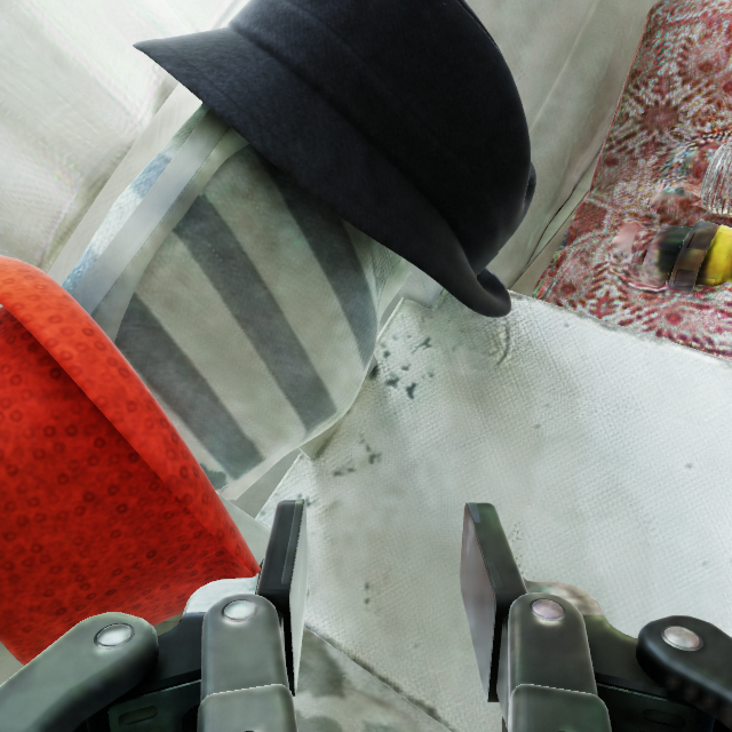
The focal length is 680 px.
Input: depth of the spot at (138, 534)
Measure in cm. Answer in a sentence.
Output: The estimated depth of the spot at (138, 534) from the camera is 27.5 cm.
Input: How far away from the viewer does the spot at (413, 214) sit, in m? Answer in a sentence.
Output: The depth of the spot at (413, 214) is 0.327 m.
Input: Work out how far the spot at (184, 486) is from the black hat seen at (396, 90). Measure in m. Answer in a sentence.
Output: Measured point to point, the spot at (184, 486) and the black hat seen at (396, 90) are 0.199 m apart.
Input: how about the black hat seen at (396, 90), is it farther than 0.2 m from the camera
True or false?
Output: true
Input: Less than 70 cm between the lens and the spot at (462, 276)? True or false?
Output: true
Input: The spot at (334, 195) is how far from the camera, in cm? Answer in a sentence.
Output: From the viewpoint of this photo, the spot at (334, 195) is 29.1 cm away.
